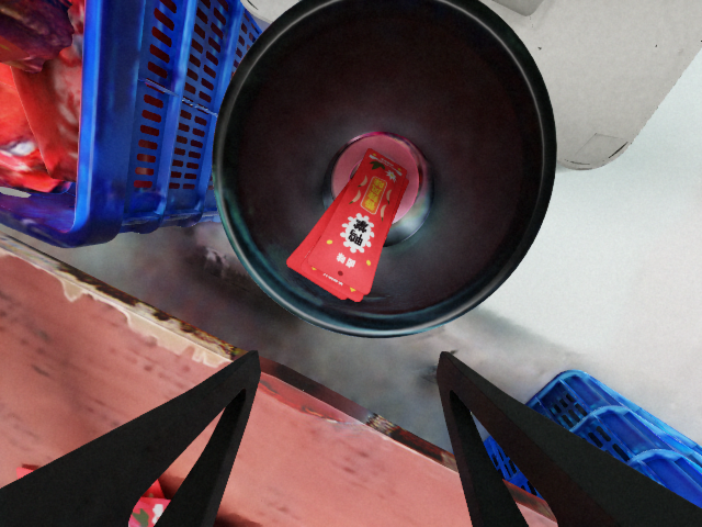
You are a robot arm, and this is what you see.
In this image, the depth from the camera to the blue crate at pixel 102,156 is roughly 11.6 inches.
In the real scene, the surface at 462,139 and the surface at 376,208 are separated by 4.5 inches, point to point.
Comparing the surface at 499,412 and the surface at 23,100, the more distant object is the surface at 23,100.
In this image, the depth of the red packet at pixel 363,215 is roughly 11.4 inches.
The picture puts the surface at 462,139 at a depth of 10.5 inches.
